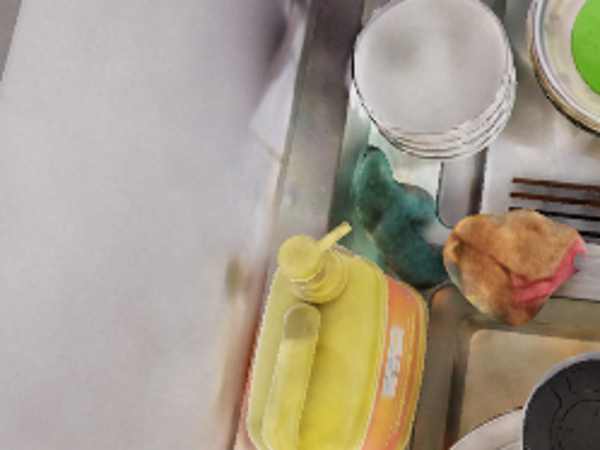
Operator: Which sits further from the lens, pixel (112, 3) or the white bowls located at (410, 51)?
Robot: The white bowls located at (410, 51)
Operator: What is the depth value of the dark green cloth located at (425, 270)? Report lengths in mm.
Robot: 880 millimeters
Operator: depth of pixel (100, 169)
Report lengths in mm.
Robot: 544 millimeters
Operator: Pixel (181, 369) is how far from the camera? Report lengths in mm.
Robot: 683 millimeters
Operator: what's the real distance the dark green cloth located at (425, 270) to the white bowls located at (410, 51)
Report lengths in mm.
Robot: 199 millimeters
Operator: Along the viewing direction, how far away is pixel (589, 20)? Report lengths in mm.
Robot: 1020 millimeters
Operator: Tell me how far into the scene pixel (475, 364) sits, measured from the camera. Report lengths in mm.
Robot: 1035 millimeters
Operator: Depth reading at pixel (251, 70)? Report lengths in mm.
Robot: 736 millimeters
